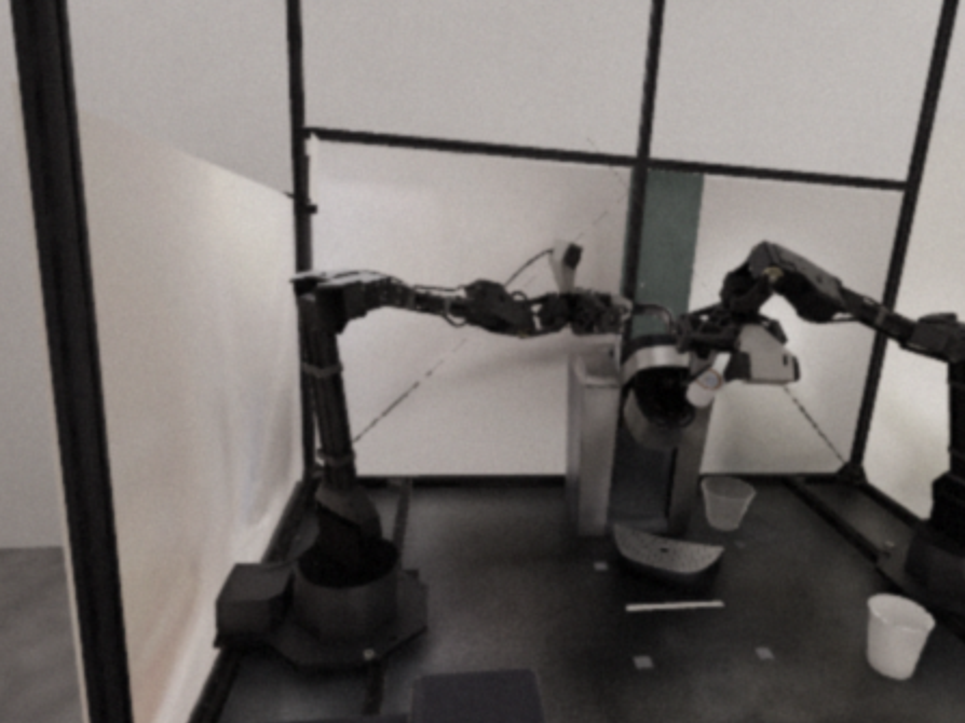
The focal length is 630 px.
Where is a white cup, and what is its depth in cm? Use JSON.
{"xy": [903, 616], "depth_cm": 85.9}
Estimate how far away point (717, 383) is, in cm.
93.4
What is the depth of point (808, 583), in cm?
102.0
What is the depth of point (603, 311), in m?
0.973
